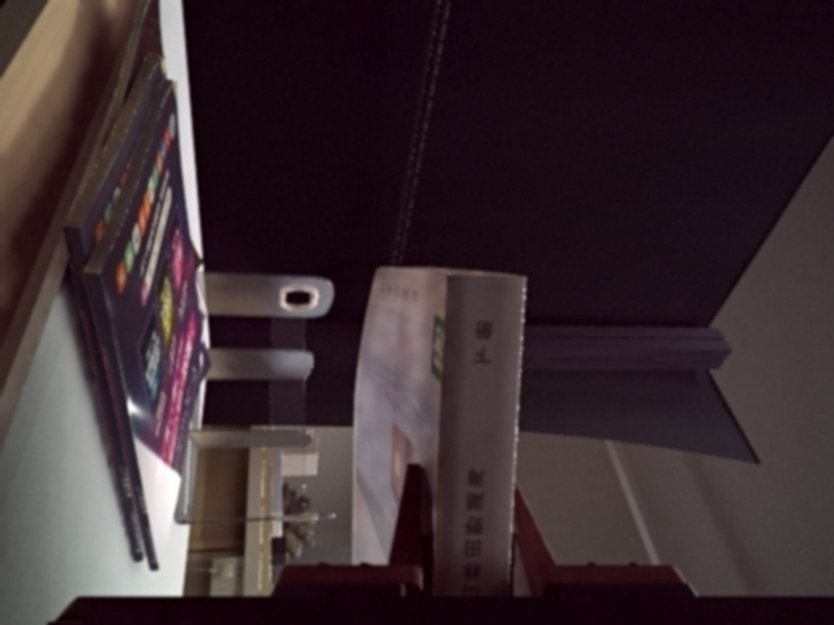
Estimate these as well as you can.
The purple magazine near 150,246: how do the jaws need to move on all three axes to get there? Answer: 15 centimetres to the left; 6 centimetres up; 18 centimetres forward
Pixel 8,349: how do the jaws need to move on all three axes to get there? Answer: 18 centimetres to the left; 2 centimetres up; 8 centimetres forward
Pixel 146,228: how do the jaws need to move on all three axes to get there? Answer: 15 centimetres to the left; 7 centimetres up; 17 centimetres forward
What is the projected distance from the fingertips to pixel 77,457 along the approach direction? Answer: 10 centimetres
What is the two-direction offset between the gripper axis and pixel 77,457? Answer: 17 centimetres to the left; 3 centimetres down
